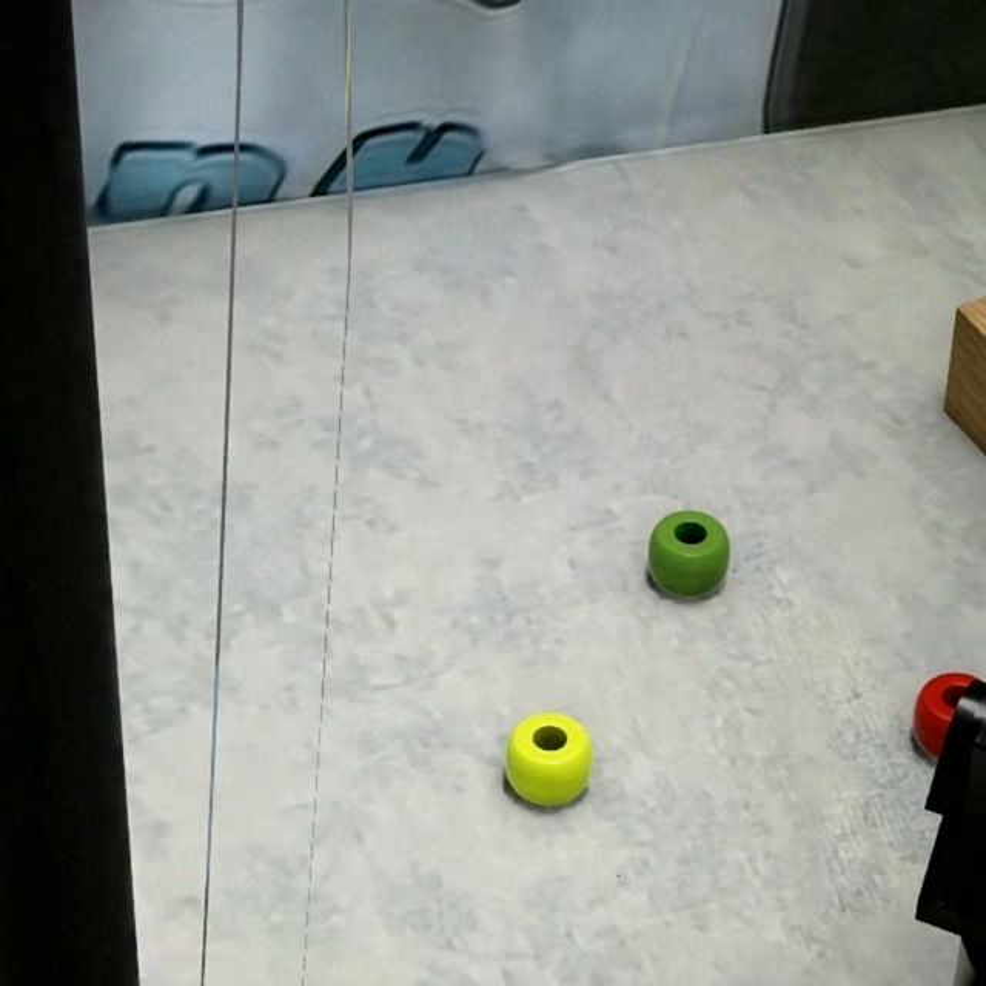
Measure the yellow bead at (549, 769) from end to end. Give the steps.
Real size ≈ 3.0 cm
Opposite edges: (549, 713), (549, 805)
Apparent size = 805 − 713 = 92 px
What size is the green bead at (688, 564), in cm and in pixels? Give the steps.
Real size ≈ 3.1 cm
Opposite edges: (688, 510), (688, 597)
Apparent size = 597 − 510 = 87 px
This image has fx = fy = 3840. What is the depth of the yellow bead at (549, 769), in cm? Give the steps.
Depth = focal length × real size ÷ apparent size = 3840 × 3.0 ÷ 92 = 125.2 cm
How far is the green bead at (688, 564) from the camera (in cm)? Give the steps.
Depth = focal length × real size ÷ apparent size = 3840 × 3.1 ÷ 87 = 136.8 cm
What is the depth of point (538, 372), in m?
1.42
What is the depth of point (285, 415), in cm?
139.9
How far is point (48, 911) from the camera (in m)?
0.56
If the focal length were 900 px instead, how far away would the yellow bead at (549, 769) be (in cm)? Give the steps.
Depth = focal length × real size ÷ apparent size = 900 × 3.0 ÷ 92 = 29.3 cm
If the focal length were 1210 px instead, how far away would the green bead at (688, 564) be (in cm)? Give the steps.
Depth = focal length × real size ÷ apparent size = 1210 × 3.1 ÷ 87 = 43.1 cm
